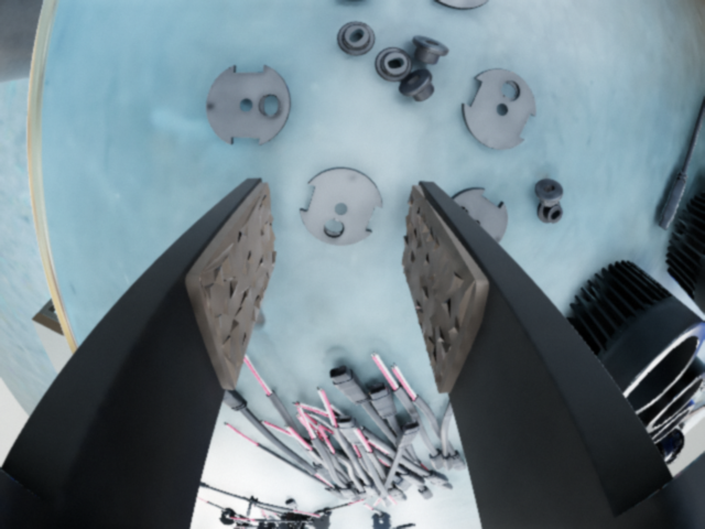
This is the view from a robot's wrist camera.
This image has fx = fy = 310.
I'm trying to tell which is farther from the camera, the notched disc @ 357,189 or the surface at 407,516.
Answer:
surface at 407,516
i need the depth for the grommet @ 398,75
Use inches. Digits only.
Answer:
2.7
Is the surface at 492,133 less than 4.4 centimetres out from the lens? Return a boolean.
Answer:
false
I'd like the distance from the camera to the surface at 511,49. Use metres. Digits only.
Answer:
0.067
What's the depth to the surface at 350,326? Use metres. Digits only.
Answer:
0.117
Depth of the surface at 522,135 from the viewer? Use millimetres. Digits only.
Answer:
80
